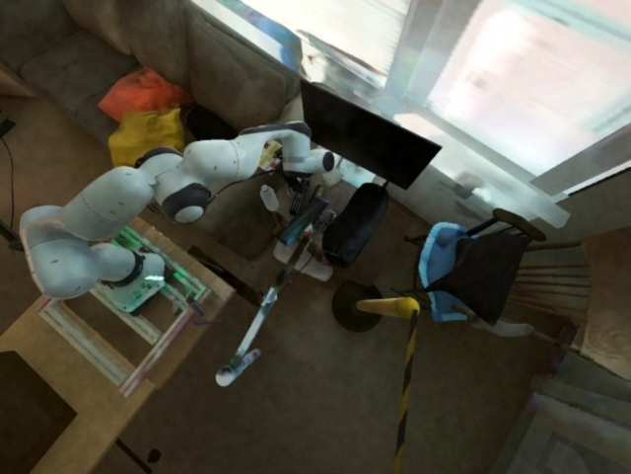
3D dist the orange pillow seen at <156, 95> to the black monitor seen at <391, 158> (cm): 144.6
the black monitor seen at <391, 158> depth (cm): 99.9
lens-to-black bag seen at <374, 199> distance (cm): 107.2
